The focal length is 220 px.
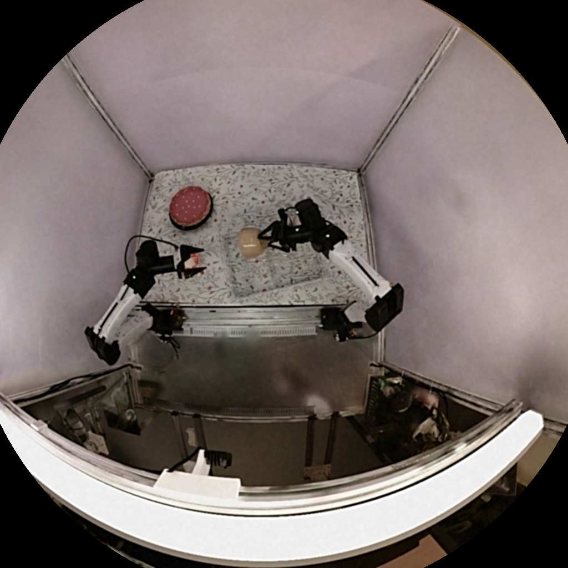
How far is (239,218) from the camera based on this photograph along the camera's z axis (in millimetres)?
952

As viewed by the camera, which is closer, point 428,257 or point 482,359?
point 482,359

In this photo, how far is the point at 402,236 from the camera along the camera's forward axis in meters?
0.79

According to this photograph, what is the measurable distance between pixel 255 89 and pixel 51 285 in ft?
3.17

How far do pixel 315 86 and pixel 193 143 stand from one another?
1.975 feet

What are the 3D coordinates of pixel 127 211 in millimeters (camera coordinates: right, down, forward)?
(-768, -359, 840)

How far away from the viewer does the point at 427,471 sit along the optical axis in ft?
0.59

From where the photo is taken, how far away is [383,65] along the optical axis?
0.41 meters

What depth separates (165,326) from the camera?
0.85 metres

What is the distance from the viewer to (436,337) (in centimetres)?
58.3

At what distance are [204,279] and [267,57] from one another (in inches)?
35.50

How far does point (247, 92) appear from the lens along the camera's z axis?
0.58 meters

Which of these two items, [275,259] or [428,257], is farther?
[275,259]

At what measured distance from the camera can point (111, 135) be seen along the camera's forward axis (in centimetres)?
57.4

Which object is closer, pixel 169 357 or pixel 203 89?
pixel 203 89

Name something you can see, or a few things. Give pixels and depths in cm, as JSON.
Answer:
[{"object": "red scalloped plate", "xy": [186, 205], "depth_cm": 89.1}, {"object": "storage basket", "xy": [378, 395], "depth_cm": 81.9}, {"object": "beige brown rounded container", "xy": [250, 236], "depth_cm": 68.8}]

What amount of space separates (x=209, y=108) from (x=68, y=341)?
1.01 meters

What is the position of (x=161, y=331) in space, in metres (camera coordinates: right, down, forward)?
(-0.571, 0.221, 0.888)
